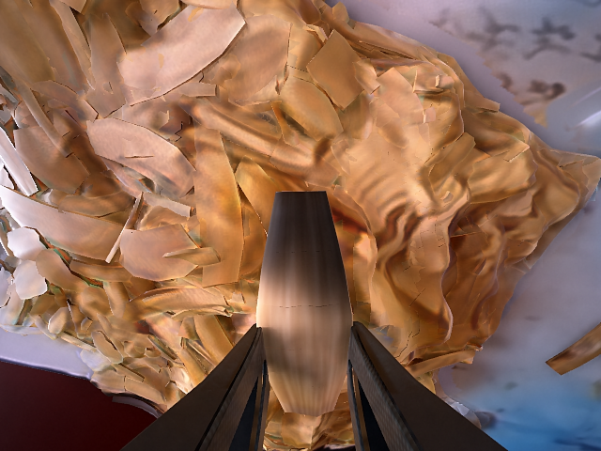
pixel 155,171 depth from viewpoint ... 12 cm
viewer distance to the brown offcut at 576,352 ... 17 cm
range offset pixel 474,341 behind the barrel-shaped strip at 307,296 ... 8 cm
